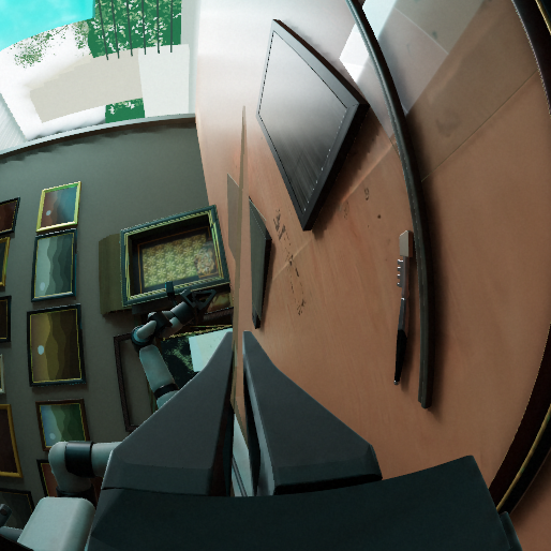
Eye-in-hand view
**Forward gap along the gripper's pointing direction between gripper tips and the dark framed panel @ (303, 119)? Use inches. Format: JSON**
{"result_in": 15.9}

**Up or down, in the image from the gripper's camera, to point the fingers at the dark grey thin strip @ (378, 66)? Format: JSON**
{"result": "up"}

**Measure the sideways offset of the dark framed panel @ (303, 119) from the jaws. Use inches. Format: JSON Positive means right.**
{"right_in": 4.3}

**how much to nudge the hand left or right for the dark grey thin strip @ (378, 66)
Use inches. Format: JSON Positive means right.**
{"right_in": 5.9}

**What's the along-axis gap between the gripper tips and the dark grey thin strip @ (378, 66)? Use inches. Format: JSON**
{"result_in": 8.8}

